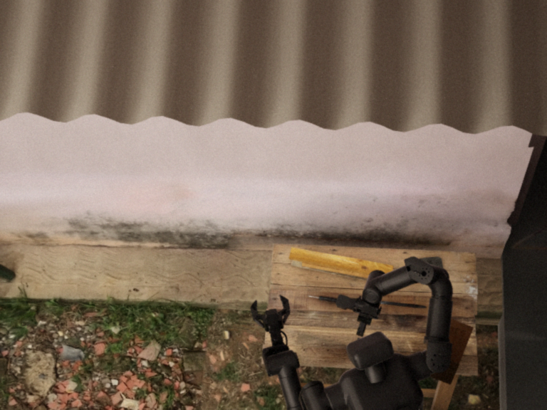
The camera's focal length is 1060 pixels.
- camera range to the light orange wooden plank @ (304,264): 14.8 ft.
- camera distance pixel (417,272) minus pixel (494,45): 3.6 ft.
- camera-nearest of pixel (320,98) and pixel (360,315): Pixel (320,98).
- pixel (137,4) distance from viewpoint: 9.5 ft.
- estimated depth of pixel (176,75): 9.1 ft.
